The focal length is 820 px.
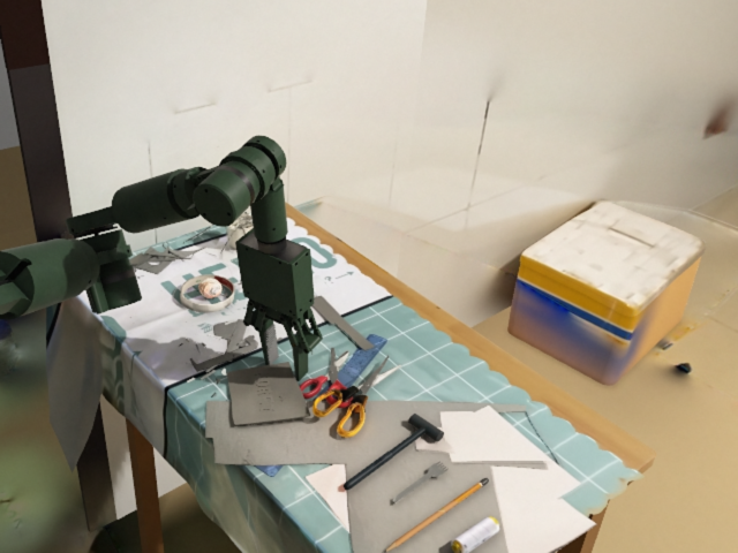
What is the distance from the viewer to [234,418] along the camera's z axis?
1099 millimetres

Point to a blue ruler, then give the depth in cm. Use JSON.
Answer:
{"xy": [353, 368], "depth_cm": 121.4}

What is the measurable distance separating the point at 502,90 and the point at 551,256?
1.912 ft

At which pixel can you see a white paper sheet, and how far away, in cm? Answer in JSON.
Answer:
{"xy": [505, 442], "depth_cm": 110.3}

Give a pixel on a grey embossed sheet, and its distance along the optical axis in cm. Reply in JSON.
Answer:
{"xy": [260, 402], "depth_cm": 112.6}

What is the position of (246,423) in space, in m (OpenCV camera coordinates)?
(-0.164, 0.196, 1.092)

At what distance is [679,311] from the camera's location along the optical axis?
275.9 cm

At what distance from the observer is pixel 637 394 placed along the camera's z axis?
2479mm

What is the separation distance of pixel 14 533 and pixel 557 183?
1.855m

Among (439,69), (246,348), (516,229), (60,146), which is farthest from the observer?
(516,229)

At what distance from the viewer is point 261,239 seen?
102.4 centimetres

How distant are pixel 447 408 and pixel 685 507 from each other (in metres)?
1.264

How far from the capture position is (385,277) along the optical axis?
142.9cm

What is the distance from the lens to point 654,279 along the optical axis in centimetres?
246.6

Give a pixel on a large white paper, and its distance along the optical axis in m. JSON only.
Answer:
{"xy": [548, 521], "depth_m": 0.999}

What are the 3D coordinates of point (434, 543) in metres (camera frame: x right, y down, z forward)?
(0.076, 0.313, 0.959)

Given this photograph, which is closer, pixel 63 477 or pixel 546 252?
pixel 63 477

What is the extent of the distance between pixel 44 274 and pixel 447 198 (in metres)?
1.495

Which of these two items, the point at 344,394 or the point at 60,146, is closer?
the point at 344,394

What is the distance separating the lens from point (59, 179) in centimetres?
144.6

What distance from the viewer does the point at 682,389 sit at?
2.513 meters

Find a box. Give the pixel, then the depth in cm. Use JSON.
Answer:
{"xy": [570, 340], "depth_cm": 252.9}
